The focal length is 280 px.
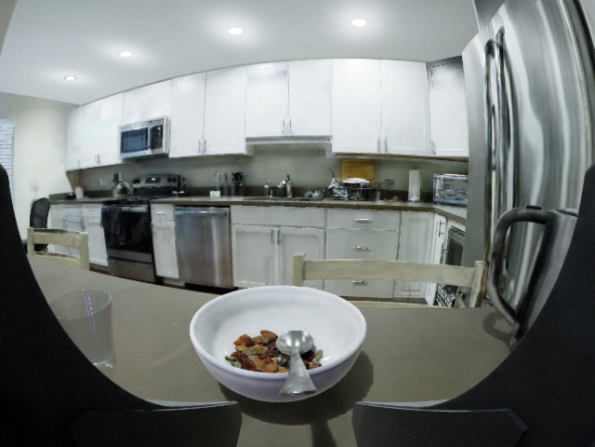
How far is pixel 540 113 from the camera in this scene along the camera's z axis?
526mm

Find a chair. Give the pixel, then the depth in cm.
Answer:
[465, 279], 55.3 cm

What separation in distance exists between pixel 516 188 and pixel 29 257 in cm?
153.7

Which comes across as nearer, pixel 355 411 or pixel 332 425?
pixel 355 411

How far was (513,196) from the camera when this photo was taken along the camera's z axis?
72.2 cm

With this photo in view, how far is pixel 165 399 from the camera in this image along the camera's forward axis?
0.21m

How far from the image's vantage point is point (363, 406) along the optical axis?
8.1cm

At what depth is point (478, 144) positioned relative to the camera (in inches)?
38.38

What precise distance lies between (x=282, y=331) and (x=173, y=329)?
6.23 inches

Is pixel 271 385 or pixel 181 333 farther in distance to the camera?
pixel 181 333

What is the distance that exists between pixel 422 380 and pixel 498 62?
943 mm

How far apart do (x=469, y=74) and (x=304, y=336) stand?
1287mm

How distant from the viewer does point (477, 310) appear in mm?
376

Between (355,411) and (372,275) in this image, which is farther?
(372,275)

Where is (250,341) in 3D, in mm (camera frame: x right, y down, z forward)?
(-48, 121, 269)

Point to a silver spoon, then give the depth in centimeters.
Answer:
(300, 345), 27.7 centimeters

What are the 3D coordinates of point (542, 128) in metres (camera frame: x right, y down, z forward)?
(0.671, -0.259, 0.530)

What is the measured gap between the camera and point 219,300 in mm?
288

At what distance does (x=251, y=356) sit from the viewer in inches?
9.94
